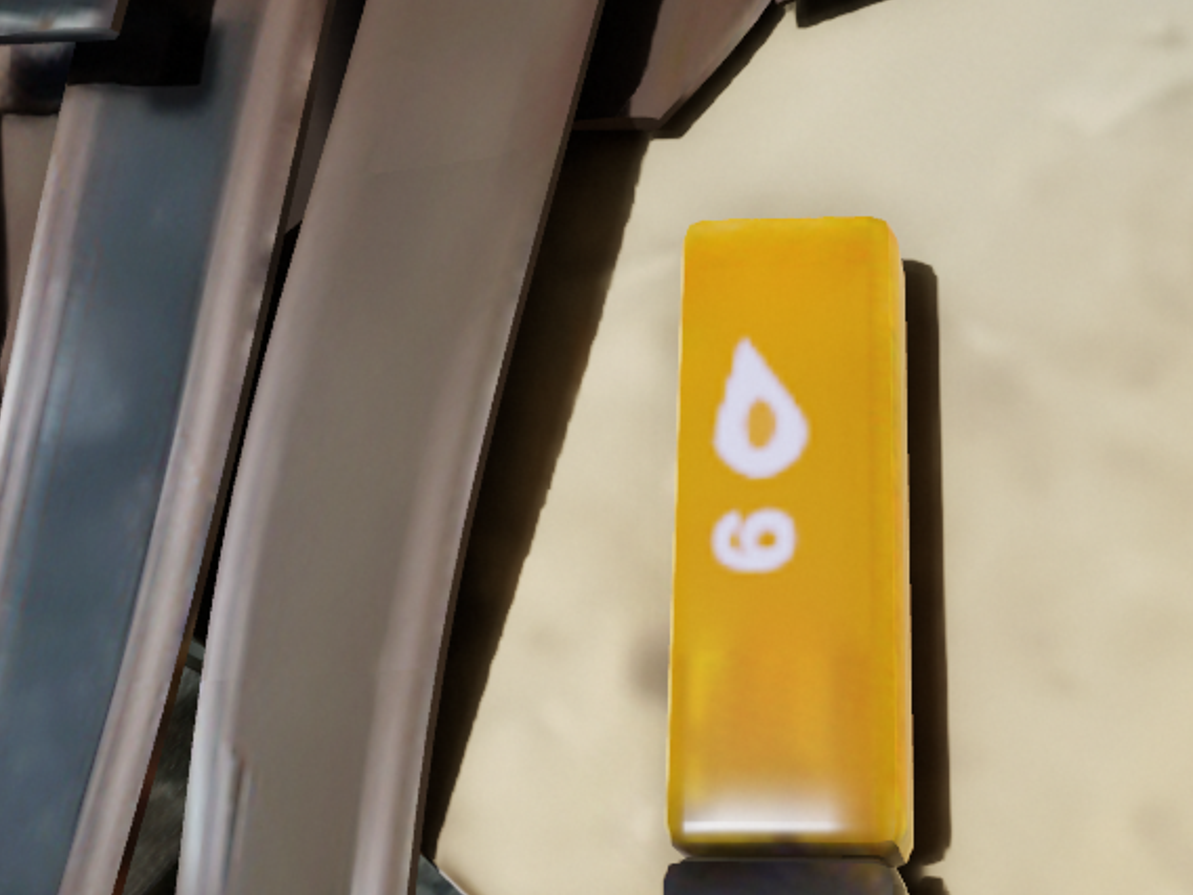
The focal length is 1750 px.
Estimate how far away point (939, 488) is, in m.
0.16
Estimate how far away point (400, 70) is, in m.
0.17
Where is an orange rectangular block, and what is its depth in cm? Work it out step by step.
Location: (822, 765)
Edge pixels: (670, 656), (911, 660)
Apparent size = sqrt((911 - 670)**2 + (660 - 656)**2) = 241 px
Real size ~ 2.0 cm
Depth = focal length * real size / apparent size = 1750 * 2.0 / 241 = 14.5 cm
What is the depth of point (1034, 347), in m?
0.16
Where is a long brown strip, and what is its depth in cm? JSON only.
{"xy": [469, 204], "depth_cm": 16.1}
